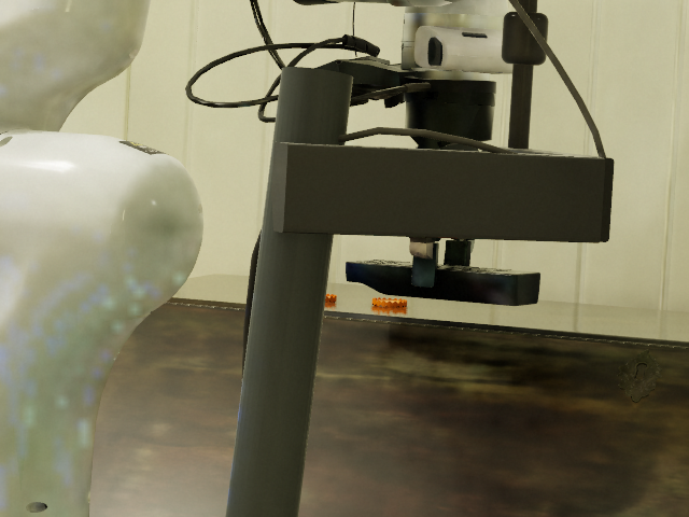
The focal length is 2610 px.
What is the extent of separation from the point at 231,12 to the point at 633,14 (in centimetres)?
41.2

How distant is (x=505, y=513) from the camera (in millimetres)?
2102

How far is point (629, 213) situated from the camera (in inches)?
98.42

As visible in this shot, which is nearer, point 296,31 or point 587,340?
point 587,340

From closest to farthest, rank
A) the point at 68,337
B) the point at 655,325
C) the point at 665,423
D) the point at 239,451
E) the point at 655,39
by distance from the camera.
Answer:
the point at 239,451 < the point at 68,337 < the point at 665,423 < the point at 655,325 < the point at 655,39

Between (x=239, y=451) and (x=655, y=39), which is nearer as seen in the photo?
(x=239, y=451)

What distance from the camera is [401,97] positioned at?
224.5 cm

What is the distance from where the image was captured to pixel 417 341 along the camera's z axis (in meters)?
2.239

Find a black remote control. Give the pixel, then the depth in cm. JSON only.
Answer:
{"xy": [461, 281], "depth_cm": 215.9}

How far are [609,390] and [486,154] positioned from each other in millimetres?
815

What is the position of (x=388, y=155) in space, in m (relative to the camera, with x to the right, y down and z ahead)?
(0.023, -0.054, 1.358)

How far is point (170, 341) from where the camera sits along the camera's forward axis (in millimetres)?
2296

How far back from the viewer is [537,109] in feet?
8.281

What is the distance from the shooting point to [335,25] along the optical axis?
258.7 cm

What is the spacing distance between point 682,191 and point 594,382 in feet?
1.217

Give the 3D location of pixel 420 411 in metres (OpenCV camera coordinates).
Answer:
(0.064, 0.129, 2.188)

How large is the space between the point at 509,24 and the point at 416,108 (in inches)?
26.76

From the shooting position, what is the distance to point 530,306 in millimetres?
2438
